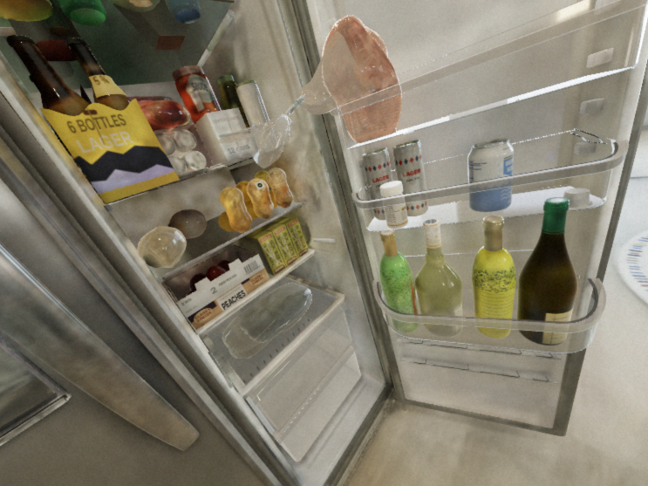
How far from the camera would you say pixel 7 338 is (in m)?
0.209

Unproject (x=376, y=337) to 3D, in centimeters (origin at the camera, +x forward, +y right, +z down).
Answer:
(86.5, 19.9, 35.4)

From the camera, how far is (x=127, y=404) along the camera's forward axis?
0.247m

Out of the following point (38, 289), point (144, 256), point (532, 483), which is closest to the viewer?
point (38, 289)

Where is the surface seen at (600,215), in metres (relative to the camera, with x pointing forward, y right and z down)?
(0.376, 0.457, -0.047)

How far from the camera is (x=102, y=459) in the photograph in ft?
0.873

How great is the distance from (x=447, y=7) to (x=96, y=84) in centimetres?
60.3

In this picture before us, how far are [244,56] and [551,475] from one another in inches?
59.35

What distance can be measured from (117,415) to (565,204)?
0.660m

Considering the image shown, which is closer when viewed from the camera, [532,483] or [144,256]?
[144,256]

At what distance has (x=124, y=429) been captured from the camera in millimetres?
277

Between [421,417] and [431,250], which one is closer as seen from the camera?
[431,250]

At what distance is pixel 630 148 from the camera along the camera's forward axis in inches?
13.84

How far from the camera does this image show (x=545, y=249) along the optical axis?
37.5 centimetres

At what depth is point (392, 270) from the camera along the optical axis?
18.81 inches

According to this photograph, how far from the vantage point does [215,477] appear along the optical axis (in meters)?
0.367

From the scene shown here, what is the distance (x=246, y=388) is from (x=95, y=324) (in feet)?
1.488
